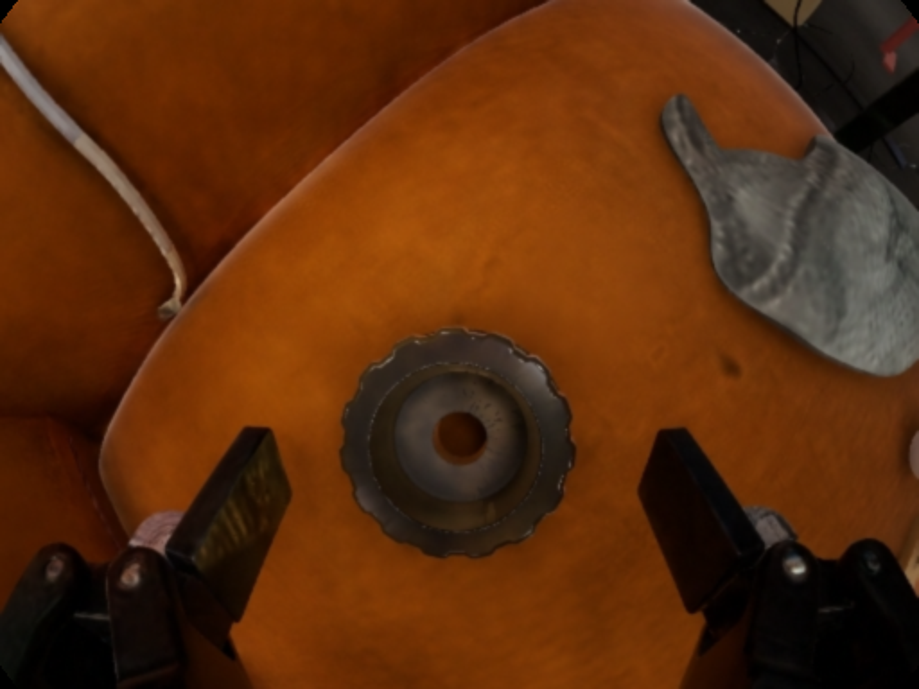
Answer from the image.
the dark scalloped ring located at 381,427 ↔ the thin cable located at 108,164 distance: 0.115 metres.
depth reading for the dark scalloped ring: 0.096 metres.
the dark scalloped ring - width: 0.056 metres.
